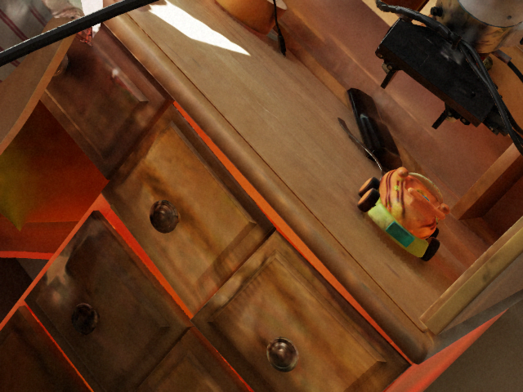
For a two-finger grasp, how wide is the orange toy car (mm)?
Around 98 millimeters, I'd say.
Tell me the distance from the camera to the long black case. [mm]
I'd estimate 1120 millimeters.
